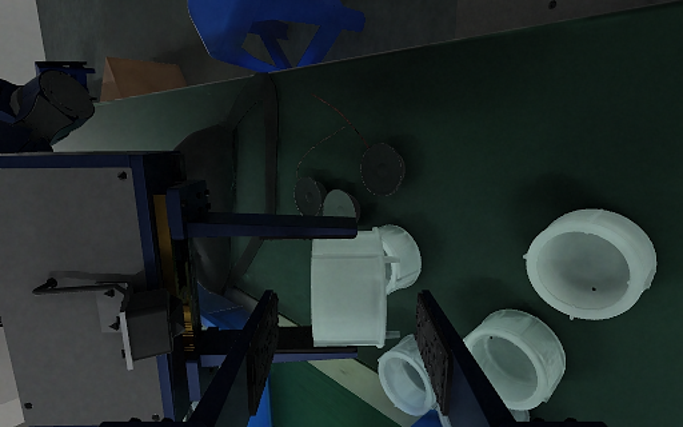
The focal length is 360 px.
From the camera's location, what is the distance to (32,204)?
174 mm

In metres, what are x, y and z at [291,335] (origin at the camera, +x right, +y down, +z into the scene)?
(-0.030, 0.073, 0.217)

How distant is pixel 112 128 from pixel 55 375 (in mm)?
1056

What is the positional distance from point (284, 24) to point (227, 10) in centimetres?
55.5

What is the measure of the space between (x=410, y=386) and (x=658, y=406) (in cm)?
20.3

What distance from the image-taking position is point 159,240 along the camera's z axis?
0.18 meters

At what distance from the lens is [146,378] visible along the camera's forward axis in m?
0.20

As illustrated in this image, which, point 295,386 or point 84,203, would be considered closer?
point 84,203

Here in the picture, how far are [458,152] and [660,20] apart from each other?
0.480ft

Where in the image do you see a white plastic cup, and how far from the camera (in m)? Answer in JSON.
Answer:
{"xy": [350, 282], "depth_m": 0.178}

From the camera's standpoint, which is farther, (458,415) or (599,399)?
(599,399)

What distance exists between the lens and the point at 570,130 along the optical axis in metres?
0.25

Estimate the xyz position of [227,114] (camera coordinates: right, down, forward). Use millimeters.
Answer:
(-183, -159, 581)

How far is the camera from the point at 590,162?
24.8 centimetres

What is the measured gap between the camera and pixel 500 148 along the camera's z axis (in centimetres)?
28.9

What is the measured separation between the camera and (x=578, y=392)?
27.7cm

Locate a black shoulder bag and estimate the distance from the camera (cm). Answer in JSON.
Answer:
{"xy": [211, 163], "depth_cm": 56.3}

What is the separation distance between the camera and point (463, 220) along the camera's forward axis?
1.054 ft

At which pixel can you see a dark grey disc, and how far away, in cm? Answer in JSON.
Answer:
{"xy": [380, 160], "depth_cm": 35.5}
